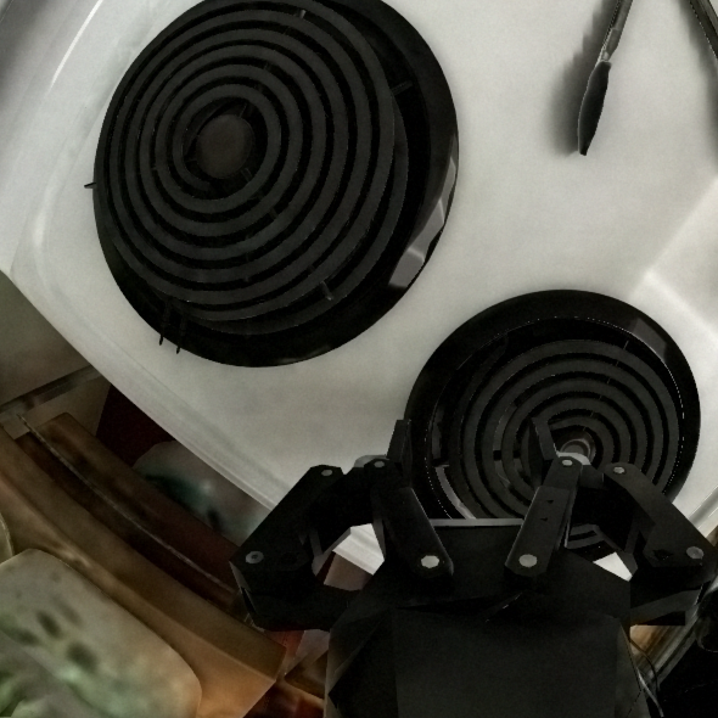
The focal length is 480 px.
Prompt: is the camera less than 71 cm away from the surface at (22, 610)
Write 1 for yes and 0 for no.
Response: 1

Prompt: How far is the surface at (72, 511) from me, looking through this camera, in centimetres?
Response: 41.4 cm

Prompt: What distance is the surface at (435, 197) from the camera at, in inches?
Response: 9.6 in

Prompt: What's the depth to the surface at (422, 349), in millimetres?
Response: 271 mm

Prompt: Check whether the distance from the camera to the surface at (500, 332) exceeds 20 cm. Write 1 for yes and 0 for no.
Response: 1

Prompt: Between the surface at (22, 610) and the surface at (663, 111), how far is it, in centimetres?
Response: 60.1 cm

